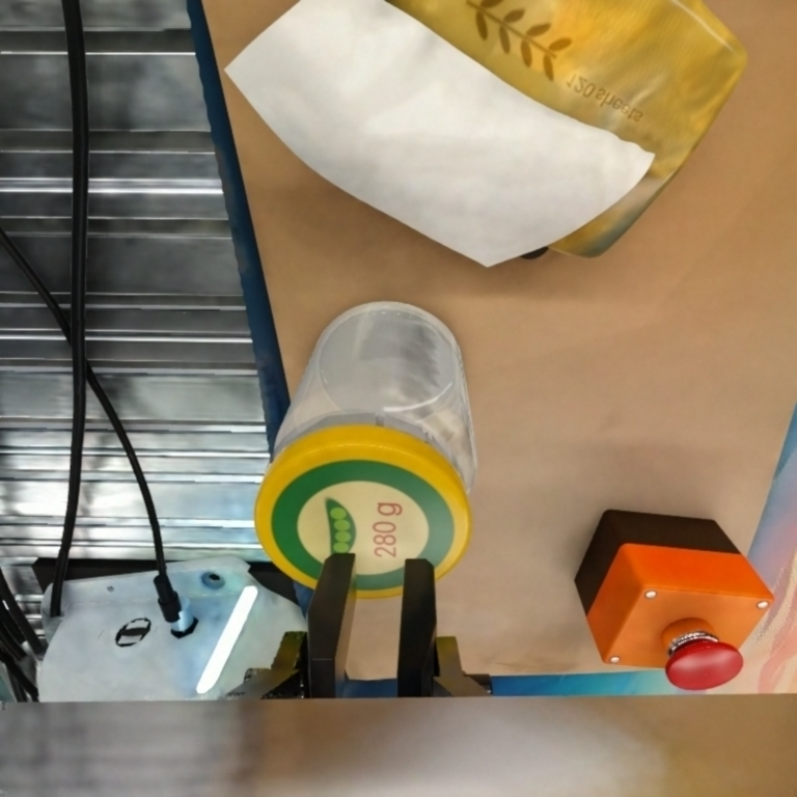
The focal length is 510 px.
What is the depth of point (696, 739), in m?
0.024
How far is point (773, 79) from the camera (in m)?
0.214
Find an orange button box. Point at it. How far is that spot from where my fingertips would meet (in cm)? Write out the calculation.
Where the fingertips would meet: at (377, 578), depth ≈ 16.4 cm
Orange button box: at (644, 561), depth ≈ 29.1 cm
Forward = object depth - fingertip depth = 29.1 - 16.4 = 12.7 cm
Right of the fingertips ≈ 14.6 cm
Down from the fingertips ≈ 3.5 cm
Total distance = √(forward² + right² + down²) = √(12.7² + 14.6² + 3.5²) = 19.7 cm
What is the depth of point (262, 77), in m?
0.172
